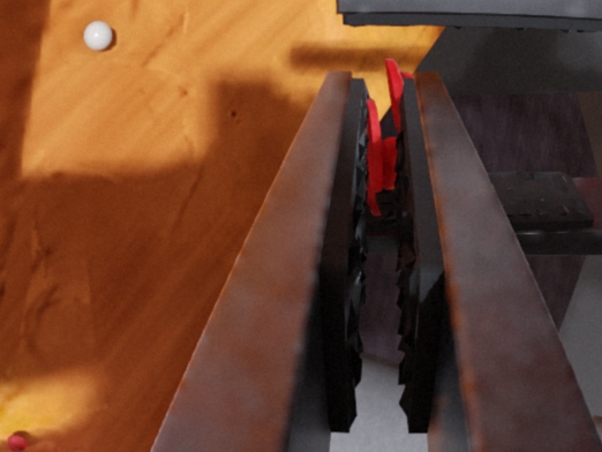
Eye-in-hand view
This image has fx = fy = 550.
| the spot at column 414, row 108 distance to camera | 7.2 cm |
| the spot at column 261, row 302 z distance from camera | 4.0 cm |
| distance the spot at column 409, row 141 to the spot at column 414, row 108 | 1.1 cm |
| Euclidean the spot at column 433, row 231–the spot at column 442, row 156 | 1.4 cm |
| the spot at column 600, row 248 camera distance | 10.5 cm |
